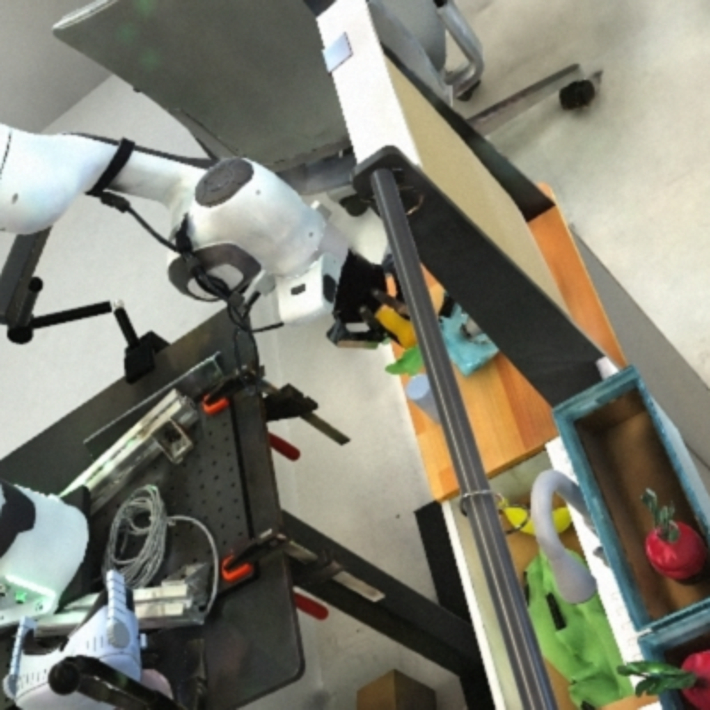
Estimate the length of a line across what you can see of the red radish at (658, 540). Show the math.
True size ≈ 4.1 cm
Endpoints: (646, 551), (681, 523)
Size in pixels = √((681 − 646)² + (551 − 523)²) = 45 px
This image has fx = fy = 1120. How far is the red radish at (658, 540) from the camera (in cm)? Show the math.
Distance from the camera = focal length × true size / size in pixels = 1120 × 4.1 / 45 = 102.0 cm
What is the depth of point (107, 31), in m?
1.81
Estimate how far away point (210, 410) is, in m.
1.54
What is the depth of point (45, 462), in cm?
178.7
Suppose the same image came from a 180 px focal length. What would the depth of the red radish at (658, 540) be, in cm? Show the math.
Distance from the camera = focal length × true size / size in pixels = 180 × 4.1 / 45 = 16.4 cm
